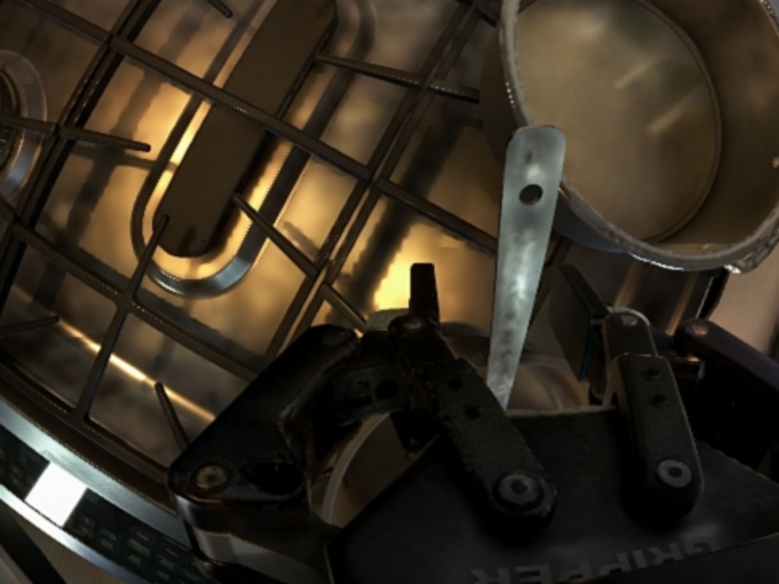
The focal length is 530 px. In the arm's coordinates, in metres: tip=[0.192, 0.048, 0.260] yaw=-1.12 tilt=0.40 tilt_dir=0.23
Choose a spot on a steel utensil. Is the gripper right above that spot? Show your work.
Steel utensil: at (518, 265)
Spot straight below the gripper: (408, 268)
Error right in the image ≈ 0.014 m
Error up in the image ≈ 0.008 m
Image right, in the arm's axes = (cos(yaw), sin(yaw)) = (cos(-1.12), sin(-1.12)) = (0.436, -0.900)
Image up, in the arm's axes = (-sin(yaw), cos(yaw)) = (0.900, 0.436)
Move = error right × image right + error up × image up = 0.014 × (0.436, -0.900) + 0.008 × (0.900, 0.436) = (0.013, -0.009) m
Target = tip + move = (0.192, 0.048) + (0.013, -0.009) = (0.205, 0.039) m
Distance to move = √(0.013² + (-0.009)²) = 0.016 m
Lined up (within 0.02 m)? 0.016 < 0.02, so yes
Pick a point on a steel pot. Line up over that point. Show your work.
Steel pot: at (674, 89)
Spot straight below the gripper: (408, 268)
Error right in the image ≈ 0.191 m
Error up in the image ≈ 0.136 m
Image right, in the arm's axes = (cos(yaw), sin(yaw)) = (cos(-1.12), sin(-1.12)) = (0.436, -0.900)
Image up, in the arm's axes = (-sin(yaw), cos(yaw)) = (0.900, 0.436)
Move = error right × image right + error up × image up = 0.191 × (0.436, -0.900) + 0.136 × (0.900, 0.436) = (0.206, -0.113) m
Target = tip + move = (0.192, 0.048) + (0.206, -0.113) = (0.398, -0.065) m
Distance to move = √(0.206² + (-0.113)²) = 0.235 m
Lined up before the move (within 0.02 m)? 0.235 ≥ 0.02, so no
